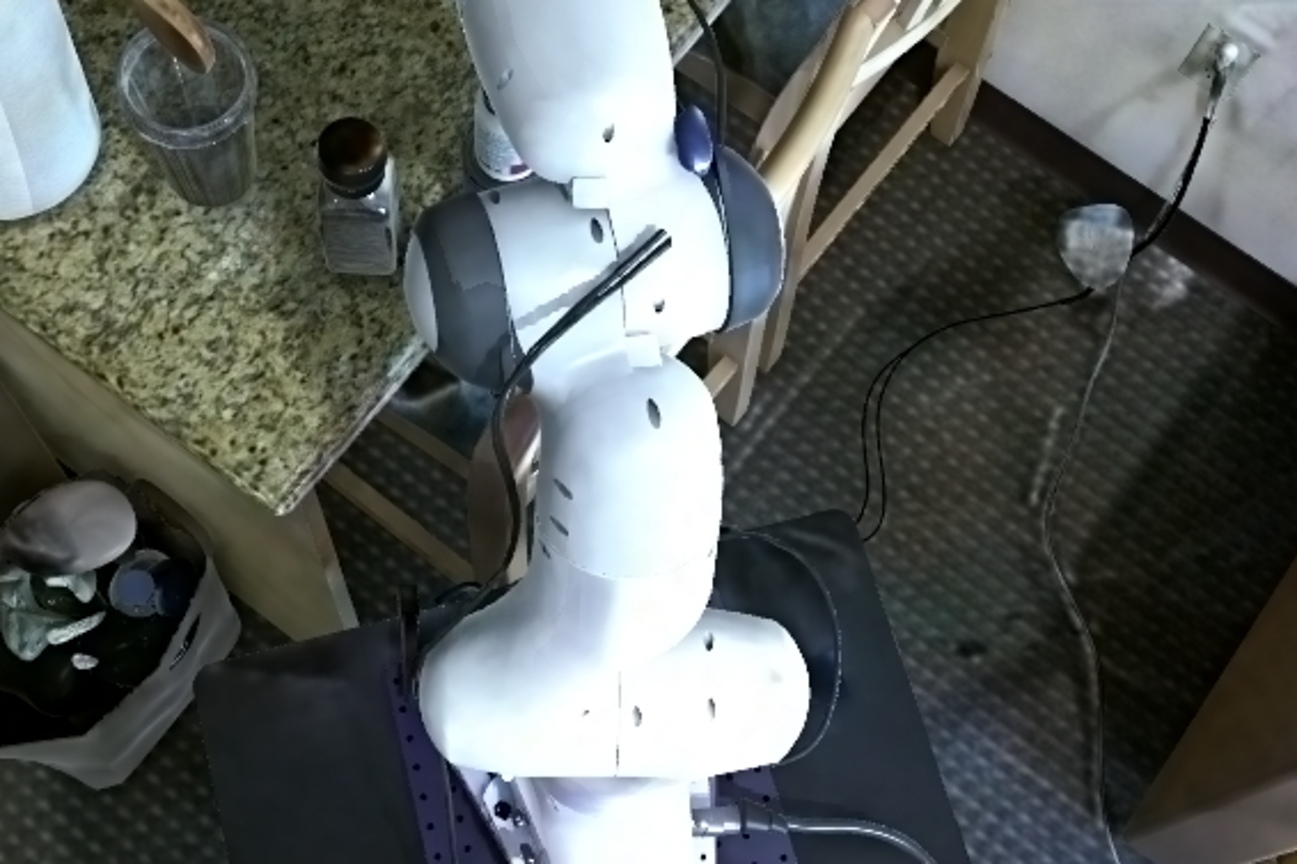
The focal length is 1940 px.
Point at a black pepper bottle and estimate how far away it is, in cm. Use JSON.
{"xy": [374, 237], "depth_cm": 149.8}
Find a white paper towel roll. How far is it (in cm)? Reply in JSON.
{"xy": [3, 85], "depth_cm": 139.8}
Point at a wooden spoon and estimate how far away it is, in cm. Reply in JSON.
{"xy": [193, 49], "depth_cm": 139.5}
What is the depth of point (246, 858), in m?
1.623
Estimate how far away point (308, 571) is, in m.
1.877
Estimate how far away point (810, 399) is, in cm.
258.8
